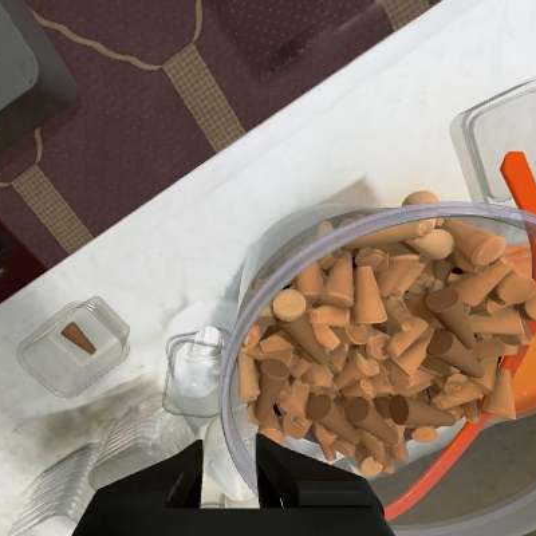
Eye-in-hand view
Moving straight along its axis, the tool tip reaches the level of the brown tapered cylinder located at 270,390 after 3 centimeters.
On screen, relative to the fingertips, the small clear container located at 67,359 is higher.
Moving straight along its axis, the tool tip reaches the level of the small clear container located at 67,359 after 20 centimeters.
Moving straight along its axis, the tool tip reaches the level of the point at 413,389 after 7 centimeters.
